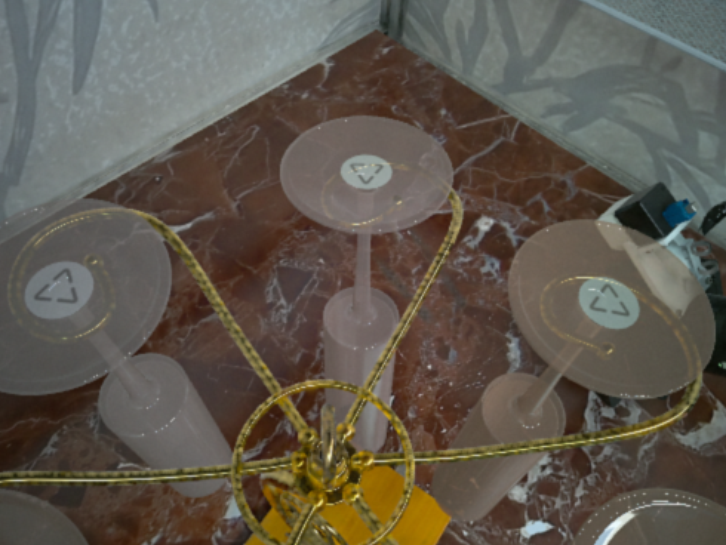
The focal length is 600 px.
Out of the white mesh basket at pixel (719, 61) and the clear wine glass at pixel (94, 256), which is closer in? The clear wine glass, by the look of it.
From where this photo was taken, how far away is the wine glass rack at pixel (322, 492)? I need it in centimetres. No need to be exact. The camera is 19 centimetres from the wine glass rack at pixel (322, 492).
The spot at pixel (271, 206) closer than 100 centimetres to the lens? yes
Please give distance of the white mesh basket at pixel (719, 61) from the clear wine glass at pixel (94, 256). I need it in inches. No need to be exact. Around 22 inches, point to point.
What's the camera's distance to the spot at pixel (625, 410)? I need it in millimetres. Maybe 552 millimetres.
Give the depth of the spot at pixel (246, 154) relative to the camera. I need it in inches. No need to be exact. Approximately 28 inches.
